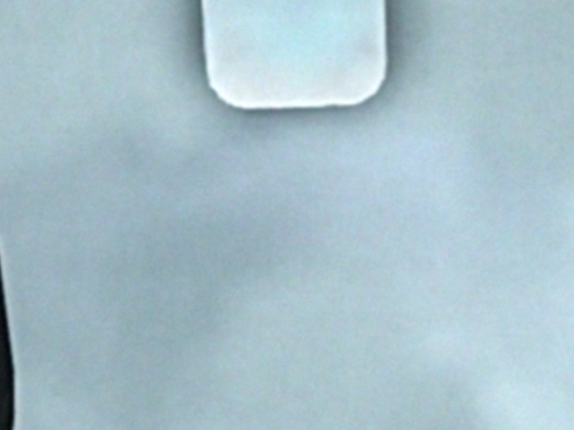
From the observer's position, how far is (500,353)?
0.507 feet

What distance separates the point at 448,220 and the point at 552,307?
1.4 centimetres

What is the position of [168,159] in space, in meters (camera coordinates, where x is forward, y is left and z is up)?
(0.150, 0.012, 0.006)

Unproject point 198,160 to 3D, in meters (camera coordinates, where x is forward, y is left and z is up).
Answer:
(0.150, 0.009, 0.006)

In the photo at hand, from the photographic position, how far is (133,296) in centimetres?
15.3

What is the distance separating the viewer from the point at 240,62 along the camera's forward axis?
142 millimetres

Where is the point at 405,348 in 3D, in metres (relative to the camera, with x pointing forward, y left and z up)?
(0.154, -0.012, -0.014)

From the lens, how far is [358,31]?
0.14 meters

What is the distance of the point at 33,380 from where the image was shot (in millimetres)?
154

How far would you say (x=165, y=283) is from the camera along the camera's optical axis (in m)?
0.15

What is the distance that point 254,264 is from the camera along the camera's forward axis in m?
0.15

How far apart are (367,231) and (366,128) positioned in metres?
0.01

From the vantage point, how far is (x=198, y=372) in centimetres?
15.5

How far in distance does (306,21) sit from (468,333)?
37 millimetres

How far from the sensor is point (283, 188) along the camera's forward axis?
0.494 feet
